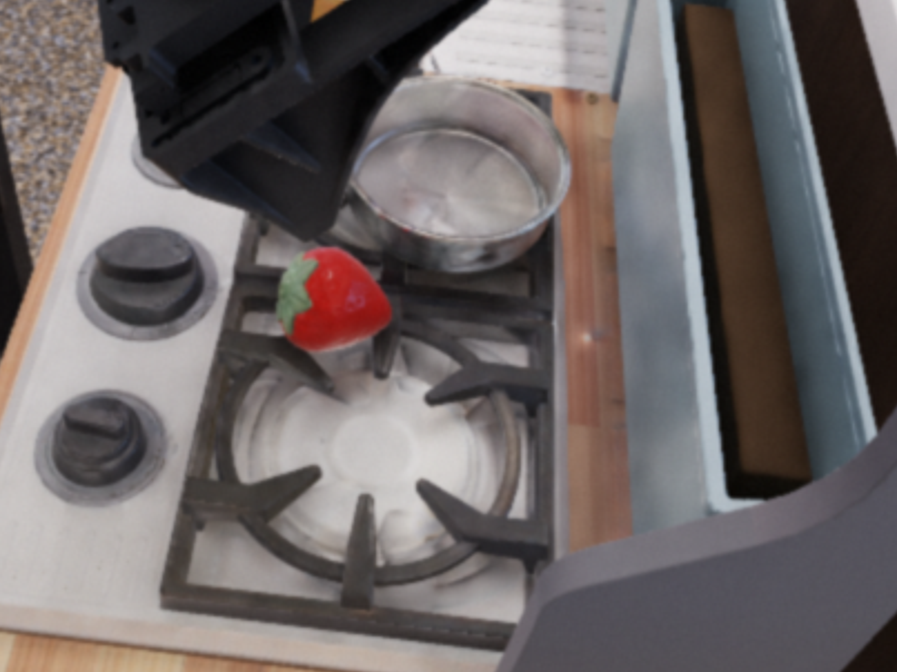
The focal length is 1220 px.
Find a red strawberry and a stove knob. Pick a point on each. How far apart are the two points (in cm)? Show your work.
Red strawberry: pixel (310, 314), depth ~ 45.2 cm
Stove knob: pixel (110, 432), depth ~ 44.5 cm
Gap across the image ~ 8.4 cm
Depth gap = 45.2 - 44.5 = 0.7 cm
Straight-line distance = sqrt(gap across the image**2 + depth gap**2) = sqrt(8.4**2 + 0.7**2) = 8.4 cm
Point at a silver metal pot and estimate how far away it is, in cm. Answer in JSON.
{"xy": [481, 201], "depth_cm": 53.3}
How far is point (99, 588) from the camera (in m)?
0.43
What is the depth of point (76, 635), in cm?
42.0
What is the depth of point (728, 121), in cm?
42.3
